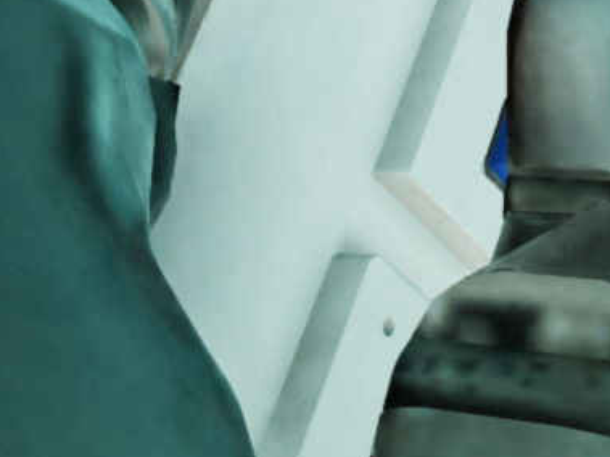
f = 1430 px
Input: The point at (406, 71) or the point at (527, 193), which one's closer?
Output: point at (527, 193)
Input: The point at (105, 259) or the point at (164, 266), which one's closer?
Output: point at (105, 259)
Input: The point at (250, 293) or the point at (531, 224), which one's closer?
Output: point at (531, 224)
